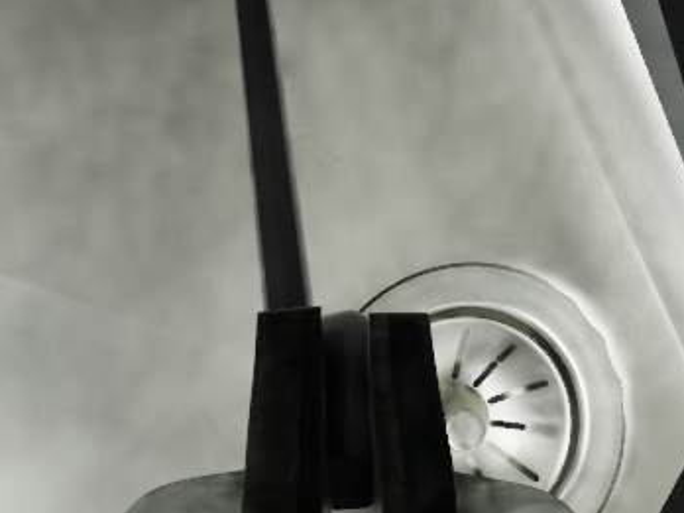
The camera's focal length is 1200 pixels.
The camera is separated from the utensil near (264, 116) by 7.5 in.
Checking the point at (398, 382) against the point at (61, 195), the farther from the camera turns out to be the point at (61, 195).
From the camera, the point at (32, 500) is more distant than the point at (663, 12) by 14.4 in.
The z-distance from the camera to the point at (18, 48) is 14.8 in.
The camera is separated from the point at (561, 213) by 16.7 in.
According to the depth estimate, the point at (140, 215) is 15.3 in from the camera.
